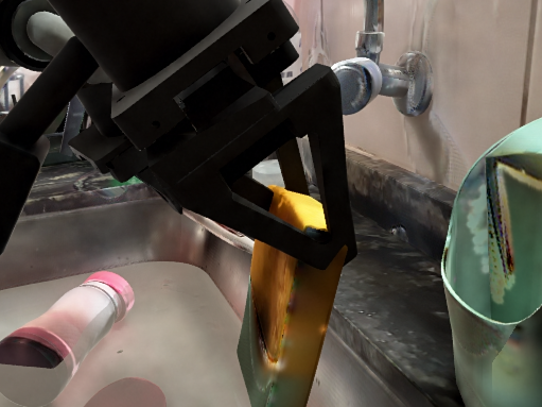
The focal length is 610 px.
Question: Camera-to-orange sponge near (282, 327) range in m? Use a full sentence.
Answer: Measured from the camera, the orange sponge near (282, 327) is 0.244 m away.

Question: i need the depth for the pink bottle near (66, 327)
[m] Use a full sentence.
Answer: The camera is separated from the pink bottle near (66, 327) by 0.574 m.

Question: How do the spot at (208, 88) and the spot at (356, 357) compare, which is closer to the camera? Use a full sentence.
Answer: When the spot at (208, 88) and the spot at (356, 357) are compared by distance to the camera, the closer is the spot at (208, 88).

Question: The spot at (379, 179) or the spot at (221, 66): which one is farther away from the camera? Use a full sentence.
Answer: Seen from the camera, of the spot at (379, 179) and the spot at (221, 66) the further one is the spot at (379, 179).

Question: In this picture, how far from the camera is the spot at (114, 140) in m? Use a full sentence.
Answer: The distance from the camera to the spot at (114, 140) comes out to 0.478 m.

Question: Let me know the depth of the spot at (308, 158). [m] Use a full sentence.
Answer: From the viewpoint of this photo, the spot at (308, 158) is 0.699 m away.

